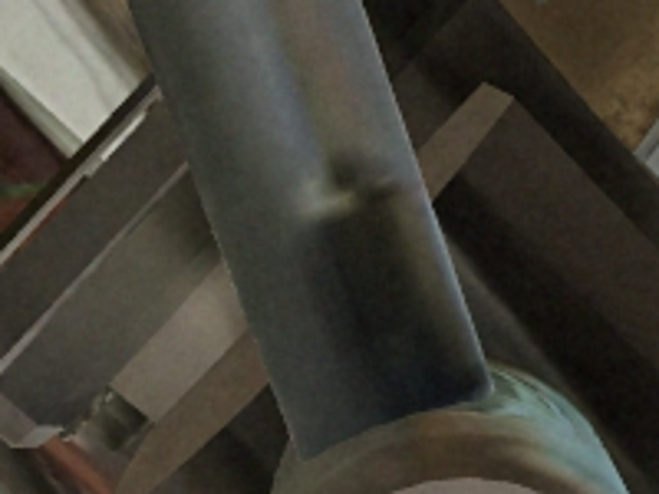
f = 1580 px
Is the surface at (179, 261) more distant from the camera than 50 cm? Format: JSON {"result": false}
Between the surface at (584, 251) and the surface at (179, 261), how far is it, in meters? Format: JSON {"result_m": 0.116}
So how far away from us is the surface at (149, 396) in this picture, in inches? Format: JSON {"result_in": 11.2}
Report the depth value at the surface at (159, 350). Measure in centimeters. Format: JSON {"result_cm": 28.3}
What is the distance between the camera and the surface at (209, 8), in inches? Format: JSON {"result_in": 5.3}
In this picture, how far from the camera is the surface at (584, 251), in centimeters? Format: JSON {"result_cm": 17.4}
